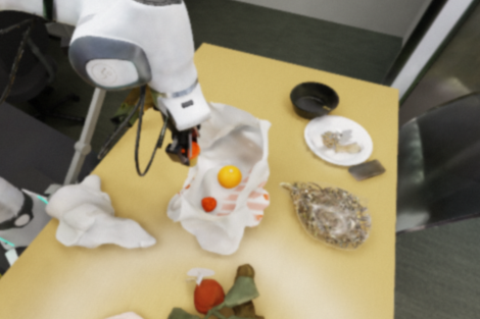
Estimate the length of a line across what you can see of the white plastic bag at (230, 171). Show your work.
Physical size ≈ 36.9 cm
Opposite edges: (202, 248), (252, 115)
Apparent size = √((252 - 202)² + (248 - 115)²) = 142 px
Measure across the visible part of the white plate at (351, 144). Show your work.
Physical size ≈ 22.9 cm
Opposite edges: (305, 129), (371, 151)
Apparent size = √((371 - 305)² + (151 - 129)²) = 70 px
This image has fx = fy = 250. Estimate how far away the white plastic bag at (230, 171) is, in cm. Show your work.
Depth = focal length · physical size / apparent size = 250 · 36.9 / 142 = 65.0 cm
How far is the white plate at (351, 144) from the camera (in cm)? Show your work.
Depth = focal length · physical size / apparent size = 250 · 22.9 / 70 = 81.8 cm
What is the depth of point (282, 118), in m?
0.95
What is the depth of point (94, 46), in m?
0.33
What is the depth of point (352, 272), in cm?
64.4
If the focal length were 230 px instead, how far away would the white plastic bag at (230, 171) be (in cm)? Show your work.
Depth = focal length · physical size / apparent size = 230 · 36.9 / 142 = 59.8 cm
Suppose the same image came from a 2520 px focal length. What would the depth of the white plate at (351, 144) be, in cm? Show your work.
Depth = focal length · physical size / apparent size = 2520 · 22.9 / 70 = 824.4 cm
